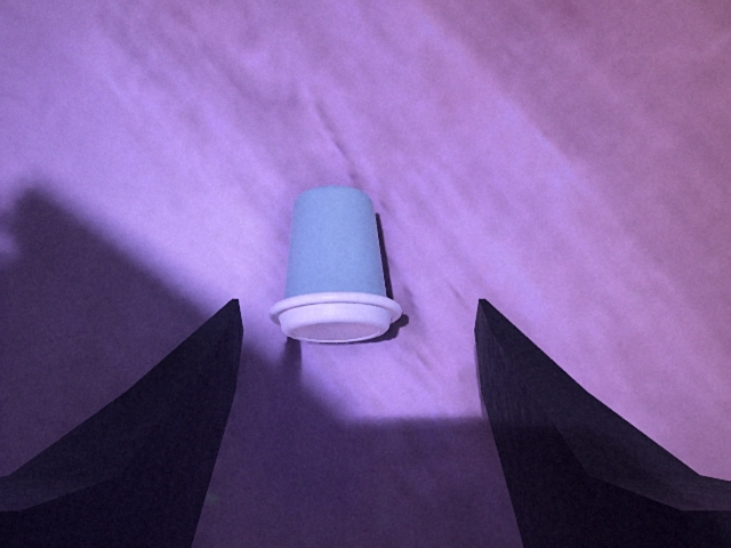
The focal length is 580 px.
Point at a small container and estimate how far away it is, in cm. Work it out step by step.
Pixel: (343, 240)
Edges: (328, 342), (362, 190)
Apparent span = sqrt((362 - 328)^2 + (342 - 190)^2) = 156 px
True span ≈ 4.6 cm
Distance from the camera = focal length * true span / apparent span = 580 * 4.6 / 156 = 17.1 cm
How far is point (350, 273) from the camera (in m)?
0.157
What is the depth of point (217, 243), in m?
0.186
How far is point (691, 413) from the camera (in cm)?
19.5
